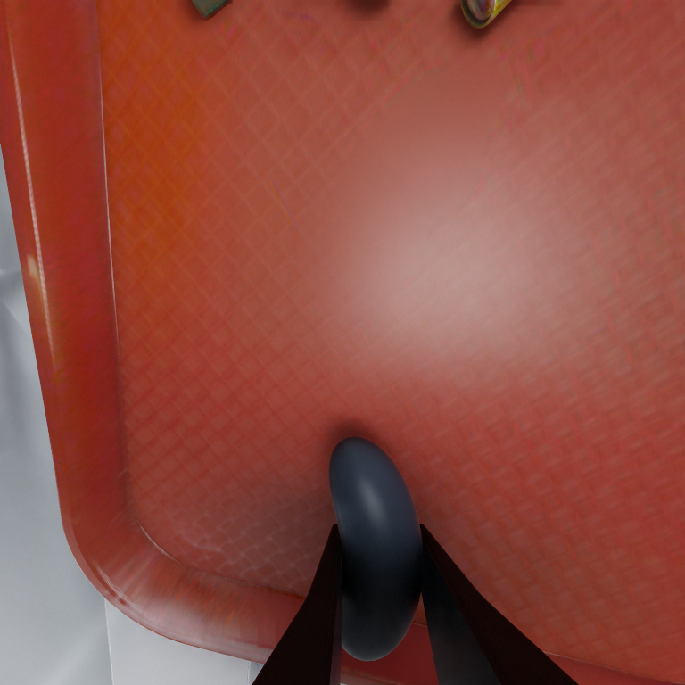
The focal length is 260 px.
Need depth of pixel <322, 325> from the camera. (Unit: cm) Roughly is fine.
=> approximately 9 cm
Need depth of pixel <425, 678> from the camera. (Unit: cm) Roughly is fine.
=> approximately 10 cm
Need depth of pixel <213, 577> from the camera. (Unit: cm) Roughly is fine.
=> approximately 12 cm
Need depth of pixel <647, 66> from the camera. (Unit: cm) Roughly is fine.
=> approximately 7 cm
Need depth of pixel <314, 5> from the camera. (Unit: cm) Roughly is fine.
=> approximately 7 cm
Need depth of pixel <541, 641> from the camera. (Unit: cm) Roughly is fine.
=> approximately 10 cm
